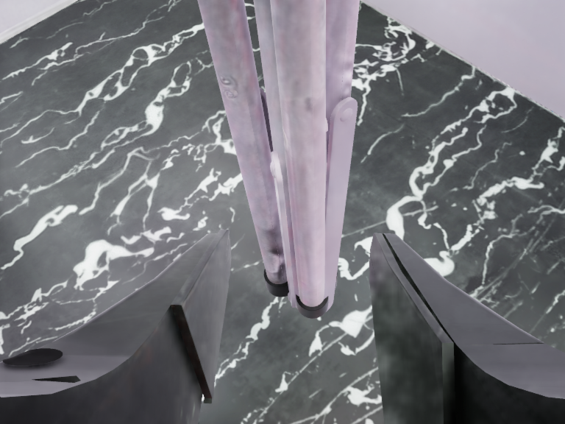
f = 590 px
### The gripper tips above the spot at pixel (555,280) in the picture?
Yes.

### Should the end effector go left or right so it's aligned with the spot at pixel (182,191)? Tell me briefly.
It's left for the spot at pixel (182,191).

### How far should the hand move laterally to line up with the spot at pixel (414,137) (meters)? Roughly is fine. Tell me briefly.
About 0.09 metres to the right.

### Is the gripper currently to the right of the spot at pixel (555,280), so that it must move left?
no

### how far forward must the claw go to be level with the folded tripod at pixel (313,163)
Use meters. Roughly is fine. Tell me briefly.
0.04 metres in the pointing direction.

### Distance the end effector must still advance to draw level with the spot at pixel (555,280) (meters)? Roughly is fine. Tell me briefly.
It's 0.12 metres.

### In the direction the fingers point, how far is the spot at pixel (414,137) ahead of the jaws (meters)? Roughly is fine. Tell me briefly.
0.25 metres from the fingertips.

